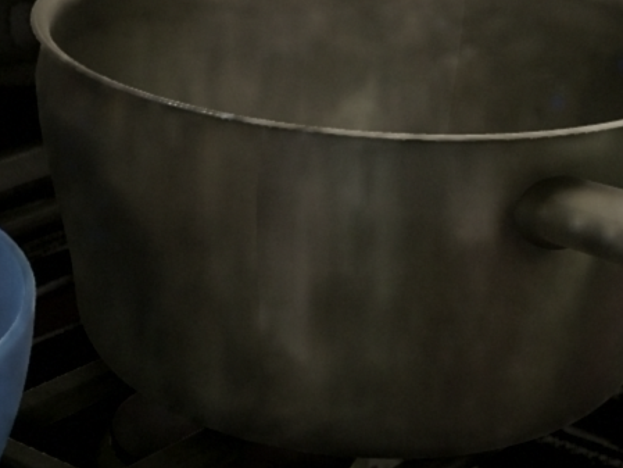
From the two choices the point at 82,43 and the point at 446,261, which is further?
the point at 82,43

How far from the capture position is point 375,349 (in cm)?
53.7

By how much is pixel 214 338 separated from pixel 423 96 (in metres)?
0.173

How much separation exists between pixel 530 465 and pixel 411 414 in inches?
6.59

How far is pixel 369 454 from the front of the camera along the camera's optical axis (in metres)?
0.558

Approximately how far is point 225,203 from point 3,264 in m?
0.056

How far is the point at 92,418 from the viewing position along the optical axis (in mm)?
712

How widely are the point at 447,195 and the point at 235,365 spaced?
7.6cm

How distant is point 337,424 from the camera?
54.9 centimetres

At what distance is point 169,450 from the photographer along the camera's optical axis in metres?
0.566

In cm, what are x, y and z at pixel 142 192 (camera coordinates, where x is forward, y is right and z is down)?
(53.6, -4.2, -1.0)

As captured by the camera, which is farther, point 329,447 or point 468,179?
point 329,447

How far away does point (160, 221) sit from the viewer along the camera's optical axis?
53.7cm

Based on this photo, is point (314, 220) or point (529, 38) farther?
point (529, 38)

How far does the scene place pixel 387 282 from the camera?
524mm

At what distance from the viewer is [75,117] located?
0.551m

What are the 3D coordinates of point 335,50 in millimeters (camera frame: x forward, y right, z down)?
(692, 8, -59)

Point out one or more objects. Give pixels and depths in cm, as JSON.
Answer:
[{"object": "metal saucepan", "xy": [507, 164], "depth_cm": 51.6}]
